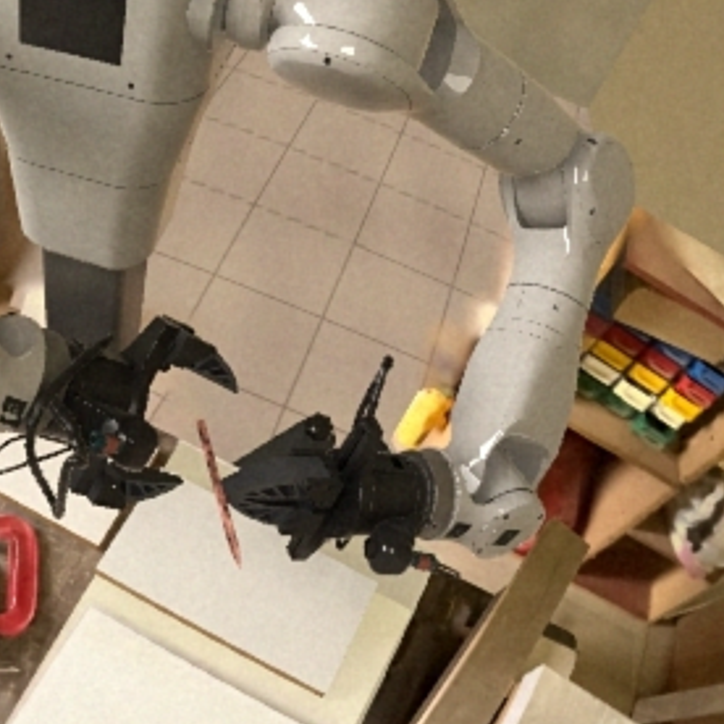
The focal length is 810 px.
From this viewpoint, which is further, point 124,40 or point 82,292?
point 82,292

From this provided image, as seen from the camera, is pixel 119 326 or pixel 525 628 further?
pixel 119 326

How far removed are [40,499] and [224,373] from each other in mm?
251

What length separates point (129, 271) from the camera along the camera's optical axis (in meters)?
0.858

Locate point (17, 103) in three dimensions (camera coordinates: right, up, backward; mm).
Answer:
(-286, 230, -629)

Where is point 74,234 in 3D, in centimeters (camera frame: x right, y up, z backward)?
(-28.1, 13.2, -76.5)

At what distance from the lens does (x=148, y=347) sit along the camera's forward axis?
22.47 inches

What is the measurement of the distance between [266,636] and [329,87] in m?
0.464

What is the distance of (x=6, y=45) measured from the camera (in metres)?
0.579

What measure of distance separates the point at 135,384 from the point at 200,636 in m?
0.264

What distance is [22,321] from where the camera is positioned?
1.658 ft

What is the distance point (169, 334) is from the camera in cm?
57.6

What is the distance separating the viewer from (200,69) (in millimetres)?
607

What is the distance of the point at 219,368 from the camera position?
61.9cm

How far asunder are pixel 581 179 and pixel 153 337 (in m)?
0.405

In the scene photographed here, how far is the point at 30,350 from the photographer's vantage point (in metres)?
0.483

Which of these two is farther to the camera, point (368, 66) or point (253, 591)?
point (253, 591)
